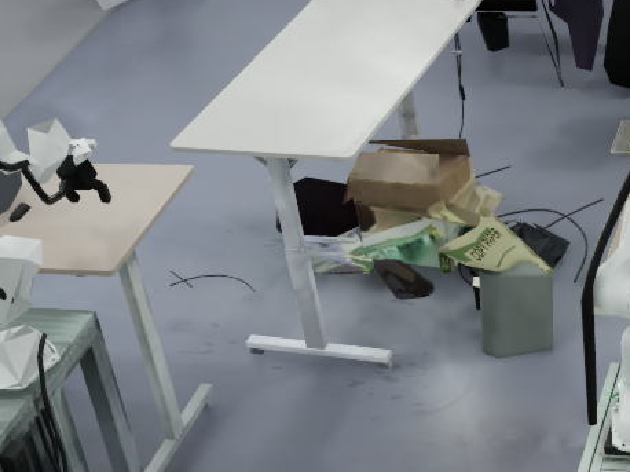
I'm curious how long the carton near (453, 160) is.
It comes to about 1.5 feet.
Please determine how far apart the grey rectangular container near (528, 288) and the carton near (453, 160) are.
About 2.4 feet.
